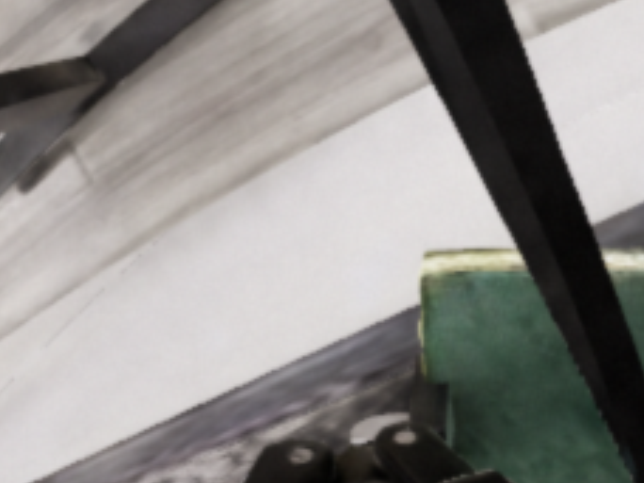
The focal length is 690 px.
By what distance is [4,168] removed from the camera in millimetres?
1016

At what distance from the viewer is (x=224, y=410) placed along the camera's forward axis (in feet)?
0.67

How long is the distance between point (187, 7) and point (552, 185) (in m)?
0.93

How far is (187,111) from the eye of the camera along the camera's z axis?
3.488 ft

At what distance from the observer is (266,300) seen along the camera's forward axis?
0.32m

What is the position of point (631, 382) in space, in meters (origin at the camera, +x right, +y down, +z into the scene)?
(0.025, 0.011, 0.050)

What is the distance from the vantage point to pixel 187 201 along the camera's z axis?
43.85 inches

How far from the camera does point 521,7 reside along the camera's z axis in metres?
0.92

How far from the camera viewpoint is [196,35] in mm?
1020

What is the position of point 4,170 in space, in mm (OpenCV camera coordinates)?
(-509, -118, 1018)

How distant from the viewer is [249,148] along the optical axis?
106.6 cm

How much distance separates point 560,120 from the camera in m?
0.35

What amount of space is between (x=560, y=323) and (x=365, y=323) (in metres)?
0.18

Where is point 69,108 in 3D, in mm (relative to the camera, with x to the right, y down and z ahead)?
(-375, -196, 957)
